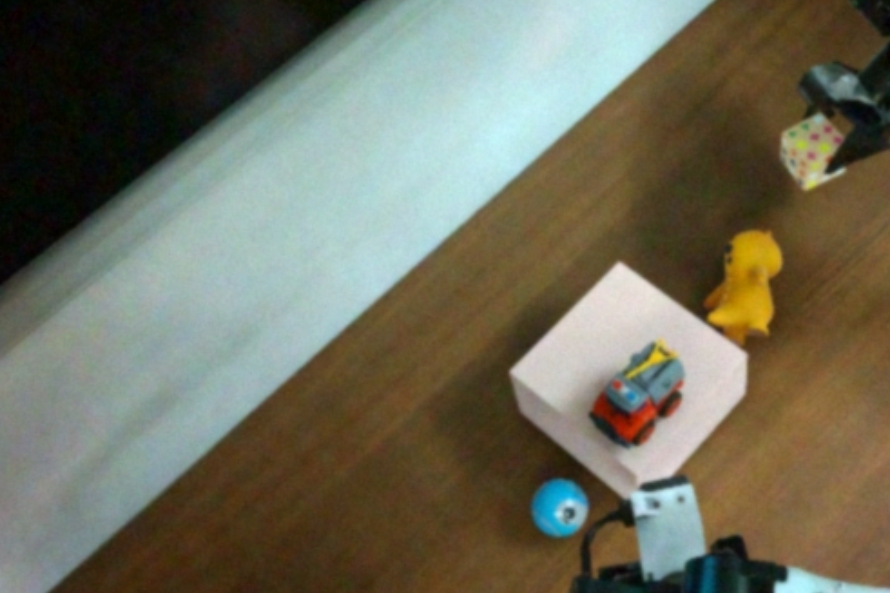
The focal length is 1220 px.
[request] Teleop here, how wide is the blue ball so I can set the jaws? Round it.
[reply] 6cm
